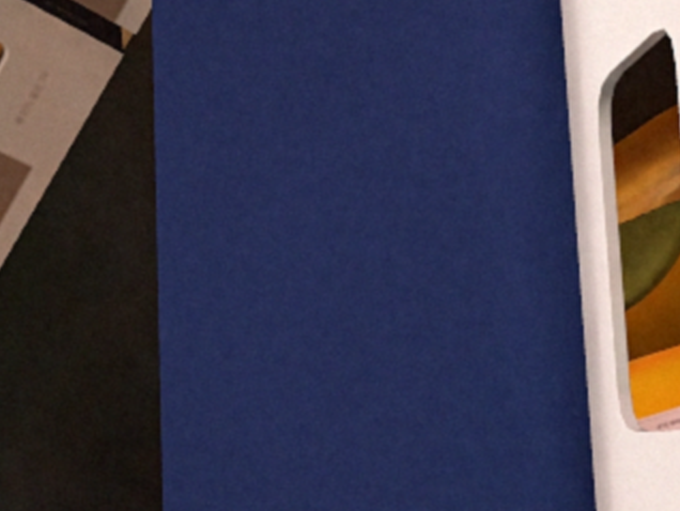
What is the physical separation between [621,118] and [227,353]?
53.4 centimetres

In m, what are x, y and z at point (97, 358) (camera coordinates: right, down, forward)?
(-0.128, 0.054, 0.635)

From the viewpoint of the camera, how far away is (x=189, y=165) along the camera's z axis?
91 millimetres

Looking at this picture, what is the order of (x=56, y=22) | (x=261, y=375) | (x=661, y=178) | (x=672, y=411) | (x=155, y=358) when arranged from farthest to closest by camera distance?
(x=155, y=358)
(x=661, y=178)
(x=672, y=411)
(x=56, y=22)
(x=261, y=375)

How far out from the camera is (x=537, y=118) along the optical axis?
0.091 metres

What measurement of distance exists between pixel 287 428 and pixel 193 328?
10 mm

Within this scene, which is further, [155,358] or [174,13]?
[155,358]

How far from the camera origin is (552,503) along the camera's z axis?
87 mm

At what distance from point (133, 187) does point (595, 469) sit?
0.529m

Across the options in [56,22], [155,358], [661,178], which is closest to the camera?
[56,22]

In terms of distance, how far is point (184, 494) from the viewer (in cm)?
8.7

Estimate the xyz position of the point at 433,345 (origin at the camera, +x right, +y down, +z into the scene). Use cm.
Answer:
(0.7, 0.7, 8.9)

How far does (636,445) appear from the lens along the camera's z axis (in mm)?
79

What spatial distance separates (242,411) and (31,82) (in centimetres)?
29.4

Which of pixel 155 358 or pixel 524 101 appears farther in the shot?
pixel 155 358

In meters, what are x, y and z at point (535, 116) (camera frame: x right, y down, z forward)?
(0.015, -0.010, 0.091)

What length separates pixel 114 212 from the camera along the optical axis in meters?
0.604

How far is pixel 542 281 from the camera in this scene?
0.089m

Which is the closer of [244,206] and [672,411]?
[244,206]

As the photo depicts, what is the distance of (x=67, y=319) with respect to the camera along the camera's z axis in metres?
0.626

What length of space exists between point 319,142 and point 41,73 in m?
0.288

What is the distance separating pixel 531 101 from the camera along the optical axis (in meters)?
0.092
